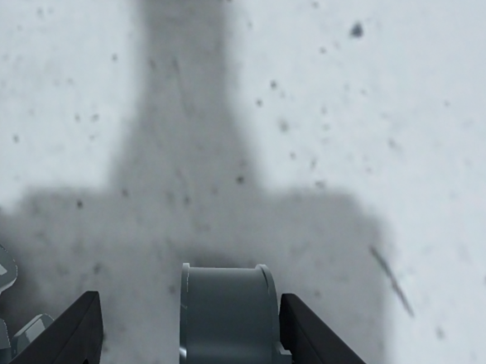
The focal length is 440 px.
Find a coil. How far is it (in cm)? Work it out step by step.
Pixel: (223, 349)
Edges: (179, 331), (279, 333)
Span in pixels = √((279 − 179)² + (333 − 331)²) = 100 px
Physical span ≈ 2.0 cm
Distance = focal length × physical span / span in pixels = 440 × 2.0 / 100 = 8.8 cm
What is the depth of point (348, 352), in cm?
7.5
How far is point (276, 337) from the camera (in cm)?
8.8
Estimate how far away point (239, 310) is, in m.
0.091
